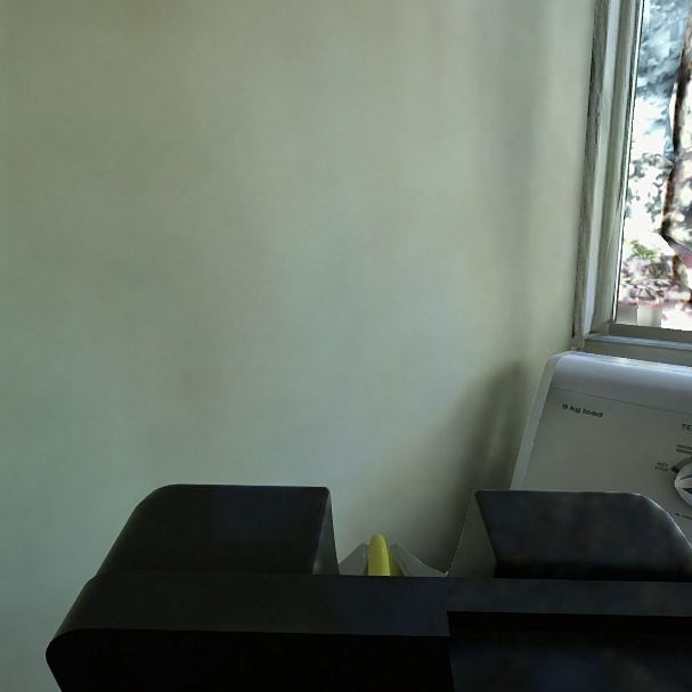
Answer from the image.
Q1. What's the camera depth reading for the small washer knob? Give it in mm. Return JSON.
A1. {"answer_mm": 403}

Q2. Could you tell me how far to the left or right the small washer knob is from the fingers? Give it in mm. Return JSON. Positive means right.
A2. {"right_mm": 266}

